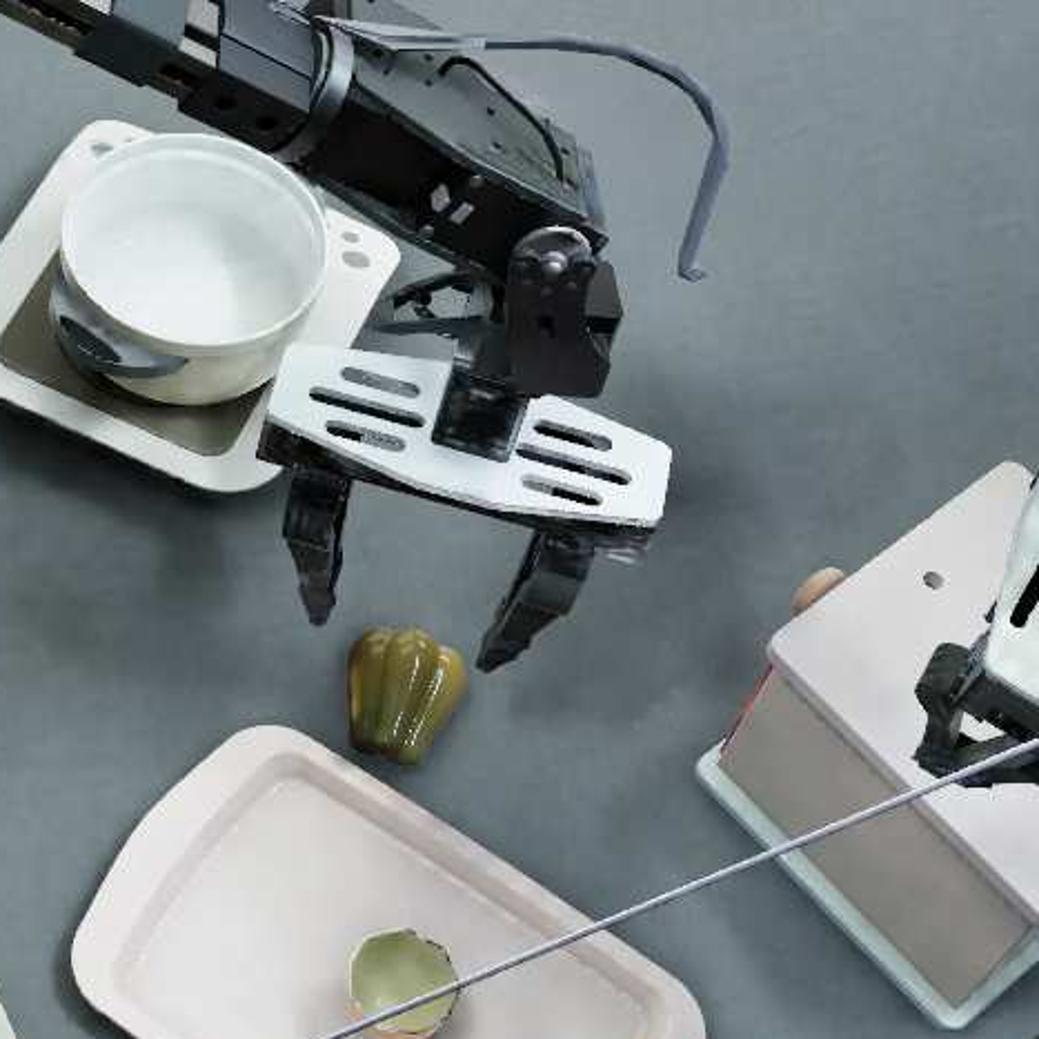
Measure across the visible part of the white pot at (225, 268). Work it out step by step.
True size ≈ 12.1 cm
Edge pixels: (164, 402), (214, 136)
Size in pixels = √((214 - 164)² + (402 - 136)²) = 271 px
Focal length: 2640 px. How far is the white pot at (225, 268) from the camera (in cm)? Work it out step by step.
Distance = focal length × true size / size in pixels = 2640 × 12.1 / 271 = 117.9 cm
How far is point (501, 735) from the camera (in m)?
1.100
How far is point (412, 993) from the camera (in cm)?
102.1
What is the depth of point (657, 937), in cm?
105.6
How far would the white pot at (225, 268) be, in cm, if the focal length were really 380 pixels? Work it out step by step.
Distance = focal length × true size / size in pixels = 380 × 12.1 / 271 = 17.0 cm
